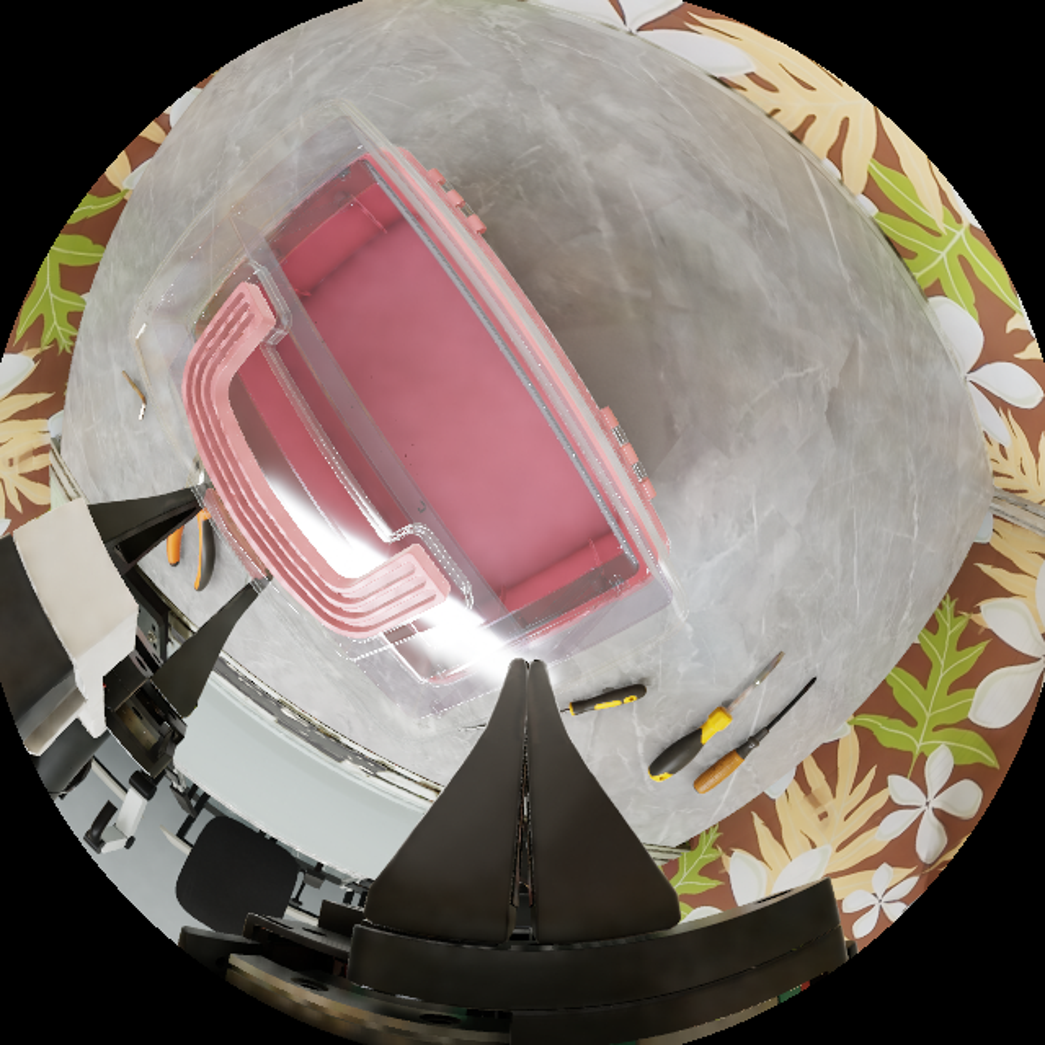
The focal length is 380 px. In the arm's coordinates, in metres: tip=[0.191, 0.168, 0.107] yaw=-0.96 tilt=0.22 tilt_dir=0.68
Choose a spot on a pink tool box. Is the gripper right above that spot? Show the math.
Pink tool box: pixel (299, 311)
Spot straight below the gripper: (525, 633)
Gap right in the picture ≈ -0.068 m
Gap up in the picture ≈ 0.105 m
Picture right, in the arm's axes = (cos(yaw), sin(yaw)) = (cos(-0.96), sin(-0.96)) = (0.574, -0.819)
Picture up, in the arm's axes = (-sin(yaw), cos(yaw)) = (0.819, 0.574)
Move = gap right · picture right + gap up · picture up = -0.068 · (0.574, -0.819) + 0.105 · (0.819, 0.574) = (0.047, 0.116) m
Target = tip + move = (0.191, 0.168) + (0.047, 0.116) = (0.238, 0.284) m
Distance to move = √(0.047² + 0.116²) = 0.125 m
Lined up (within 0.02 m)? 0.125 ≥ 0.02, so no
